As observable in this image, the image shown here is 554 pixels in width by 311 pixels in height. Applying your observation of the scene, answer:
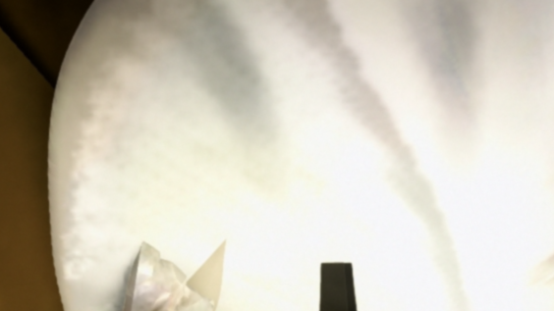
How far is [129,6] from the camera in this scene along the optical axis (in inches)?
7.04

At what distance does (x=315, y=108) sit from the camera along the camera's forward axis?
200 millimetres

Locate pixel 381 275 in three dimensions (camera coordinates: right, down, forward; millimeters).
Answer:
(36, 41, 243)

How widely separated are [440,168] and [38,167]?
0.177m

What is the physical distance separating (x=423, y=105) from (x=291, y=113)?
38 millimetres

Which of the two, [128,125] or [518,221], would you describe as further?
[518,221]

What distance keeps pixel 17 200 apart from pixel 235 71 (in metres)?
0.141

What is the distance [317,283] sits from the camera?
0.242 metres

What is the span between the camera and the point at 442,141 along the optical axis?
21.0 centimetres

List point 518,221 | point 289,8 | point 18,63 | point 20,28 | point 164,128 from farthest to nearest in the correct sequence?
point 20,28 → point 18,63 → point 518,221 → point 164,128 → point 289,8

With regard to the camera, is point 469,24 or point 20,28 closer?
point 469,24

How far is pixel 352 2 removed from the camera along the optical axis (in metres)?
0.180

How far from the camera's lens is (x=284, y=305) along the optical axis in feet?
0.812

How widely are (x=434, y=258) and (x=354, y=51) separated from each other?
0.087 meters

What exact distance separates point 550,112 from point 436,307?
0.088 m

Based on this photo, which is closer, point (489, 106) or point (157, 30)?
point (157, 30)

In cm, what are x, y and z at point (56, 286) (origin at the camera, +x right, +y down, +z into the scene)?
(-9.0, 5.4, 29.7)

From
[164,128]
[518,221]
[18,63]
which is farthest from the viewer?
[18,63]

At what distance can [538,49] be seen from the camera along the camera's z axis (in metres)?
0.193

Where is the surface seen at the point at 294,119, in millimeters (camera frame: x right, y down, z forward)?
(5, -10, 202)

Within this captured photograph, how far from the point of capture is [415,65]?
0.633 ft

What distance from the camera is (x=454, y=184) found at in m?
0.221

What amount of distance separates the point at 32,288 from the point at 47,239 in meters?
0.024
